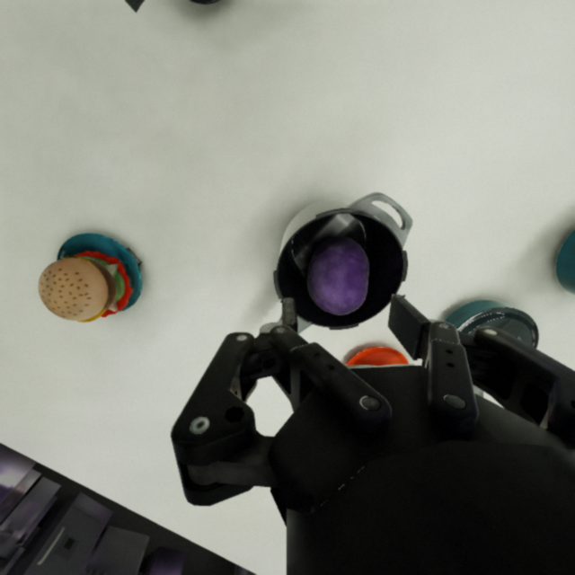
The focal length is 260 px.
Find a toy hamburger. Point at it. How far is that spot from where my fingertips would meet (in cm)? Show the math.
Where the fingertips would meet: pixel (340, 308), depth ~ 17.7 cm
Toy hamburger: pixel (90, 278), depth ~ 26.0 cm
Ahead = object depth - fingertip depth = 26.0 - 17.7 = 8.3 cm
Right of the fingertips ~ -23.4 cm
Down from the fingertips ~ -2.3 cm
Total distance = sqrt(ahead**2 + right**2 + down**2) = sqrt(8.3**2 + (-23.4)**2 + (-2.3)**2) = 24.9 cm
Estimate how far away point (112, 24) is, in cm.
23.8
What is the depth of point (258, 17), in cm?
23.7
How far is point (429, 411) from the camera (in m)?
0.08
